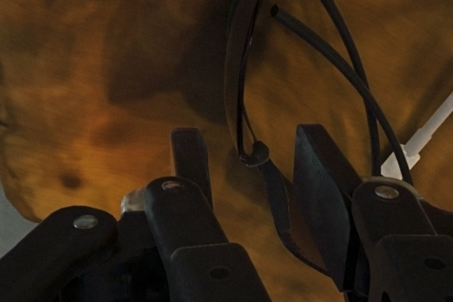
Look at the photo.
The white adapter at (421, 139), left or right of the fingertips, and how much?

right: 7.5 cm

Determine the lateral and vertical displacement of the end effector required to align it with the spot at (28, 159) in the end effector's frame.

left: 6.8 cm, down: 2.5 cm

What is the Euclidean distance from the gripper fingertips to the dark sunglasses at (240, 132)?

2.7 cm

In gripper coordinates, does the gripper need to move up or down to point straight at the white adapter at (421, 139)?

down

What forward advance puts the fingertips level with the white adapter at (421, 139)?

5.9 cm

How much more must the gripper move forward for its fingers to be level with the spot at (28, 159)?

6.0 cm

